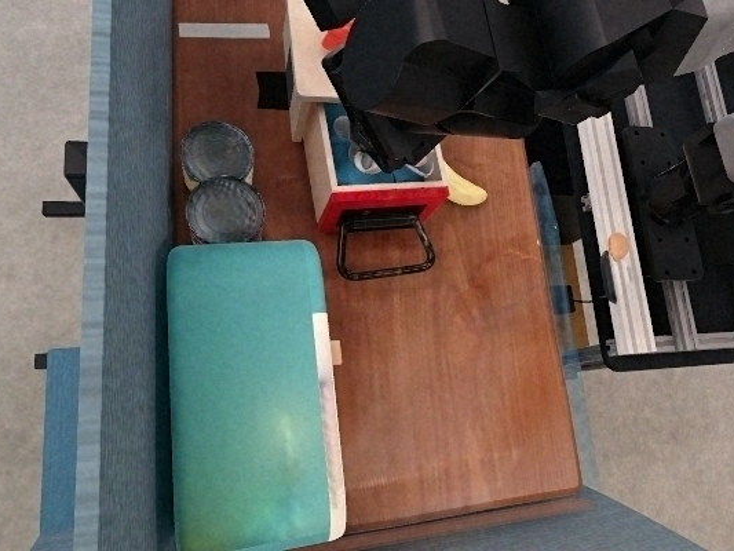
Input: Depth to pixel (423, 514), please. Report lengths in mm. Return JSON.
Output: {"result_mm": 516}
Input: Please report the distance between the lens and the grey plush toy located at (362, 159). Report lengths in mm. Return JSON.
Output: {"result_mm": 479}
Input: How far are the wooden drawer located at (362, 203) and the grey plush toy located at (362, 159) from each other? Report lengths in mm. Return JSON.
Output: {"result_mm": 40}
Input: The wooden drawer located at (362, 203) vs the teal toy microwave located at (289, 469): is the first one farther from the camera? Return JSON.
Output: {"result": true}
